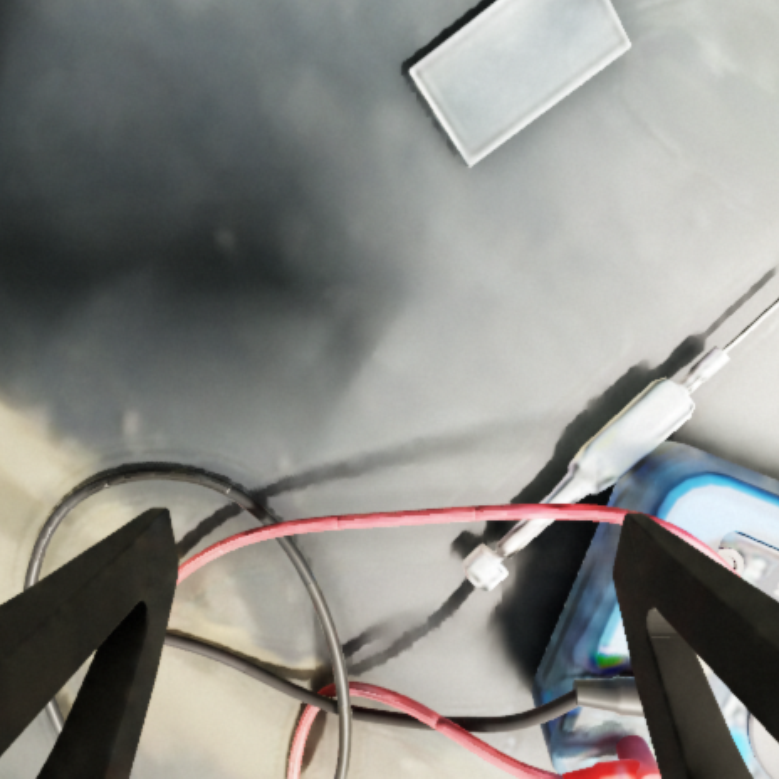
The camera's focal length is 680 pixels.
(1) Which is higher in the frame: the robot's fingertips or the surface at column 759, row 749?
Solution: The robot's fingertips.
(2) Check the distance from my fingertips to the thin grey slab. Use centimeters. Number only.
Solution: 11.8
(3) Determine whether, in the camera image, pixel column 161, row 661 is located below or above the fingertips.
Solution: Below.
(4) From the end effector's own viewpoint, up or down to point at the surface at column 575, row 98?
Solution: up
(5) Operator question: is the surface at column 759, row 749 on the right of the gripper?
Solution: Yes.
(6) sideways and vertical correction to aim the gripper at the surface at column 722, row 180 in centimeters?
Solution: right 8.8 / up 3.7
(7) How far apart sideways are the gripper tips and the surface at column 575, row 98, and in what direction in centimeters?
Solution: right 4.8
